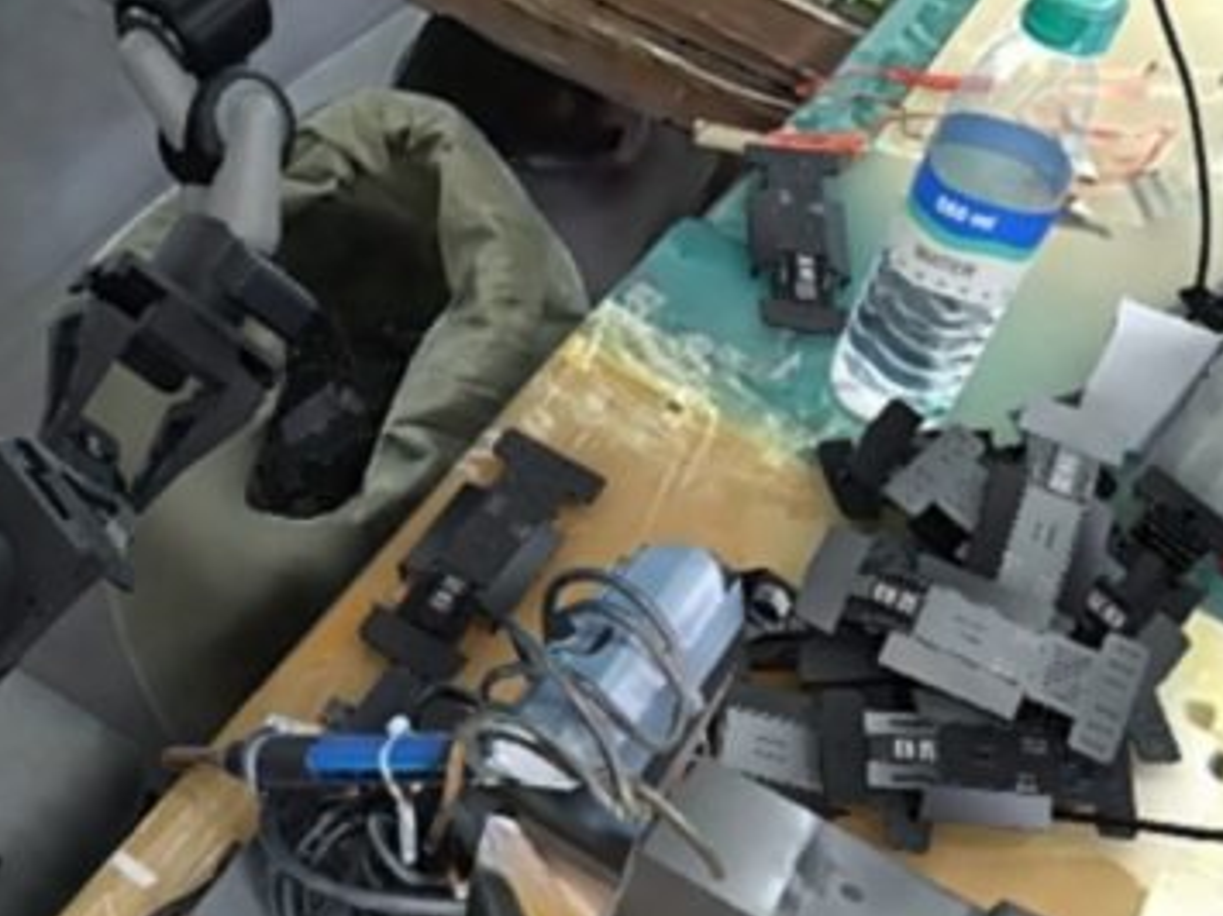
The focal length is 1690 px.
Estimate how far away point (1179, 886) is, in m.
0.639
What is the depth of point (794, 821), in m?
0.443
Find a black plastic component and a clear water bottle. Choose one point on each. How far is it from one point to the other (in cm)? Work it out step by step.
Black plastic component: pixel (976, 759), depth ≈ 63.1 cm
Clear water bottle: pixel (1031, 118), depth ≈ 63.9 cm
Difference in the image plane ≈ 24.1 cm
Depth difference = 63.9 - 63.1 = 0.8 cm
Straight-line distance = √(difference in the image plane² + depth difference²) = √(24.1² + 0.8²) = 24.1 cm
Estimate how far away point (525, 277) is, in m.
1.241
